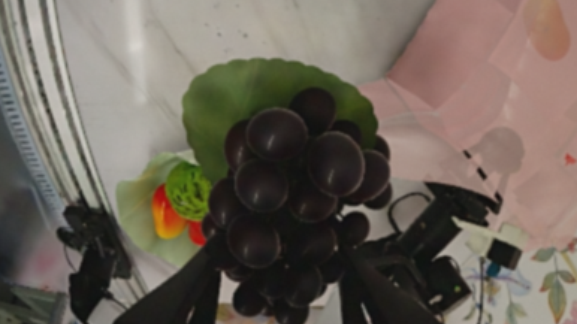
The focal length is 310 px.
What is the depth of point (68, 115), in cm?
30.4
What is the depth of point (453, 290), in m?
0.32
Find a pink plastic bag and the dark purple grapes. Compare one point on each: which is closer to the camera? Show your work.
Pink plastic bag: at (571, 81), depth: about 12.9 cm
Dark purple grapes: at (263, 203), depth: about 10.0 cm
Depths: 10.0 < 12.9
Closer: dark purple grapes
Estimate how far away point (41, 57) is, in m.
0.23
